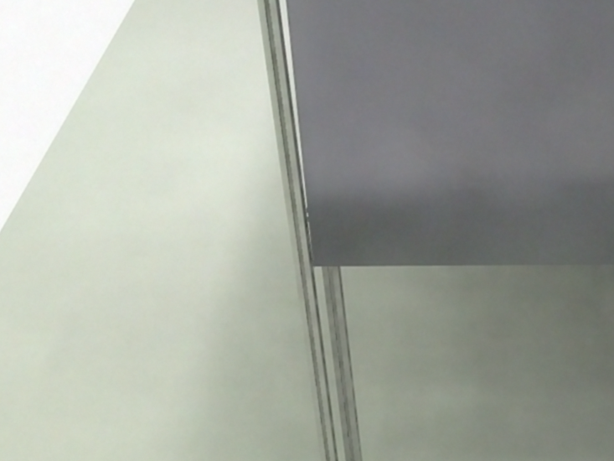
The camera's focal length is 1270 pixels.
* **point (290,95) range from camera (metres):** 2.1
* **camera depth of point (379,194) (metres):** 2.2
* **distance from camera to point (120,201) (metres):** 3.8
* **point (290,95) to point (404,436) straight line (metres):** 1.0
* **point (208,287) distance to camera (metres):** 3.4
